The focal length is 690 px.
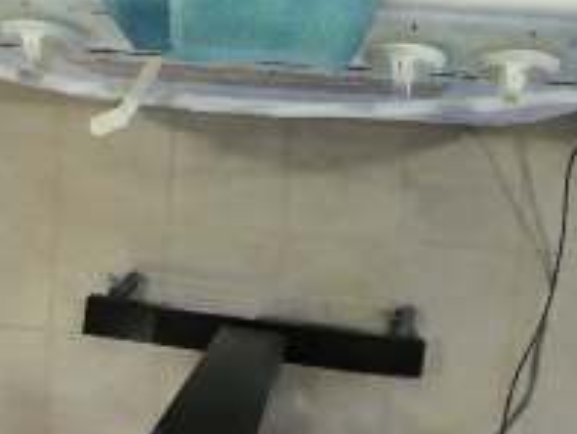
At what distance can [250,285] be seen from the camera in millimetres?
1360

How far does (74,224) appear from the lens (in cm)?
137.2

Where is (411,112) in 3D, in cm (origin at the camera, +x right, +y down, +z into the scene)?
(9.9, -8.5, 54.9)

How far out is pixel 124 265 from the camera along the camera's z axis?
4.508 ft

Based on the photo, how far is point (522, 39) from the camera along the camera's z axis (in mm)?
444

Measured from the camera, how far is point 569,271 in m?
1.311

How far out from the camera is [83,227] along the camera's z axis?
1.372 m

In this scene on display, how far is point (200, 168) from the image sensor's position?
1342mm

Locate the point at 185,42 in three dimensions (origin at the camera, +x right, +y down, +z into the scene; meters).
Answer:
(-0.063, -0.108, 0.422)

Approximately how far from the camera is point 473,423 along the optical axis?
4.450ft

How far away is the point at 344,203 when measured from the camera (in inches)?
52.30

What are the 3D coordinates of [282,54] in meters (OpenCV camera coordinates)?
(-0.003, -0.101, 0.419)
